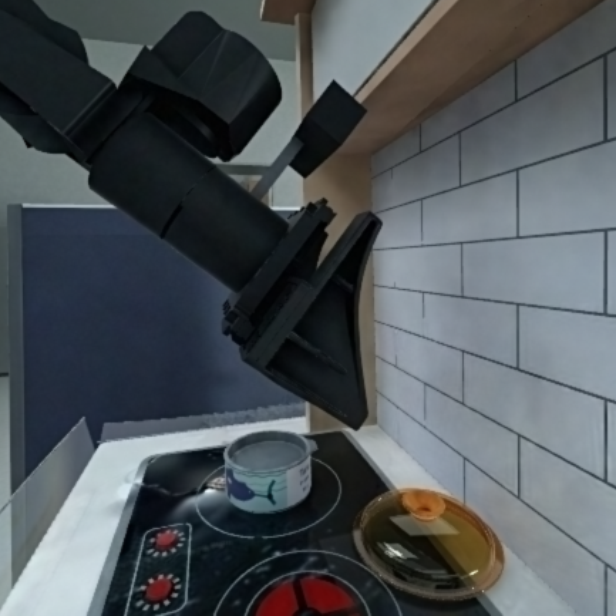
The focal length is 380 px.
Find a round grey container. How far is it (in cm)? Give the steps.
Position in the image: (266, 474)
Edge pixels: (224, 470), (309, 470)
Size in pixels = 309 - 224 = 85 px
Real size ≈ 6.1 cm
Distance = focal length × real size / size in pixels = 380 × 6.1 / 85 = 27.3 cm
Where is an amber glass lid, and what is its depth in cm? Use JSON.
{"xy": [409, 539], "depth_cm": 21.1}
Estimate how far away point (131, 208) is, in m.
0.213
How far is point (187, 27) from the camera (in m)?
0.220
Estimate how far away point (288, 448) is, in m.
0.309
